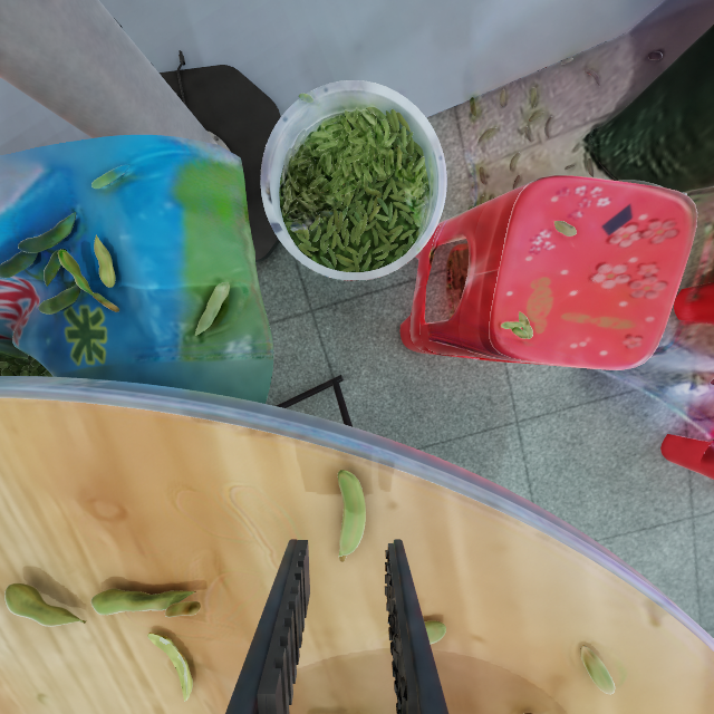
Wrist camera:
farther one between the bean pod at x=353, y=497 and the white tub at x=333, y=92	white tub
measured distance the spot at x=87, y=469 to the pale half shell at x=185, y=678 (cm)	13.8
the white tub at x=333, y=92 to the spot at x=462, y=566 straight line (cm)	78.5
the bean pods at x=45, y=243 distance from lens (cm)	18.8
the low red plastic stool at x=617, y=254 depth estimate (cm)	37.9
